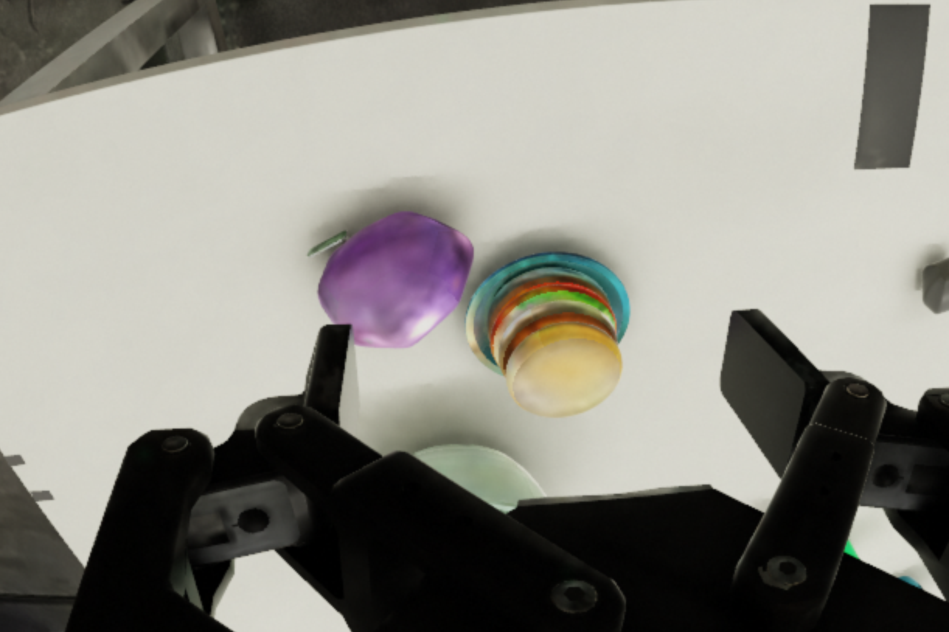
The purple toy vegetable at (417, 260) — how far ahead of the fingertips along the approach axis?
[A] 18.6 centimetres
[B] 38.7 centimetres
A
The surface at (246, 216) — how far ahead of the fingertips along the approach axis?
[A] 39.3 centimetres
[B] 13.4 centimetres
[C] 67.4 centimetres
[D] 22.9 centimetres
D
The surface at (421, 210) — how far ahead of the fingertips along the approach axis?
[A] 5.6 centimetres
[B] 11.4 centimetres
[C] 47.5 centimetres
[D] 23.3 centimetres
D
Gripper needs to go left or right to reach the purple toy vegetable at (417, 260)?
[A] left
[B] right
A
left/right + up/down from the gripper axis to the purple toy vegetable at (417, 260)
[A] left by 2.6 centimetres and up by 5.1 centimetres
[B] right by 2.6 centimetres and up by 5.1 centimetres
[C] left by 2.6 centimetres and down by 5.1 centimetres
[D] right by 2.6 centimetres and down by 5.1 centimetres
C
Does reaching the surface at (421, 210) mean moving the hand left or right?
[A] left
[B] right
A
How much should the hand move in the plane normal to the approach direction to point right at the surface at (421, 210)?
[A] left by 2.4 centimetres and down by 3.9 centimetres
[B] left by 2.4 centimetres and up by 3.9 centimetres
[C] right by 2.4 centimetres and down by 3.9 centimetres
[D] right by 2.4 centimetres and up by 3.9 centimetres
A
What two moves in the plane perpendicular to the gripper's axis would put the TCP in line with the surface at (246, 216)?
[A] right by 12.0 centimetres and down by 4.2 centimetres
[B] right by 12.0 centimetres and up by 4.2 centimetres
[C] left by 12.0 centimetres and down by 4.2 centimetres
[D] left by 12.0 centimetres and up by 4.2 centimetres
C
